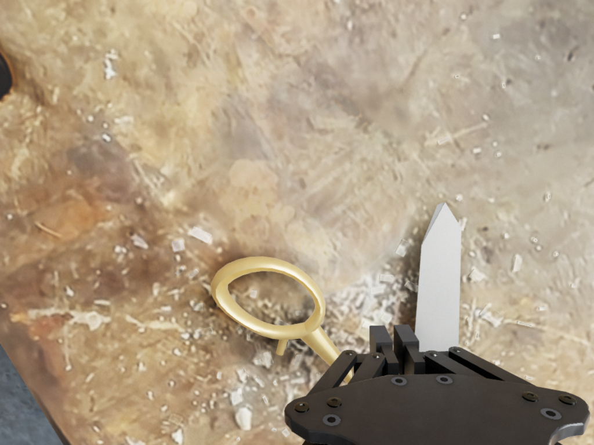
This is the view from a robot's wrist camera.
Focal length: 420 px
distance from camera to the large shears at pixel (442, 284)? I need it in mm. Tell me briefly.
Depth: 198 millimetres.
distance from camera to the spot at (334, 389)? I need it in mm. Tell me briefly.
Depth: 135 millimetres.
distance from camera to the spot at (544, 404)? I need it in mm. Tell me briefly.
Depth: 124 millimetres.
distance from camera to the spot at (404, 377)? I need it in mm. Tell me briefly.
Depth: 141 millimetres.
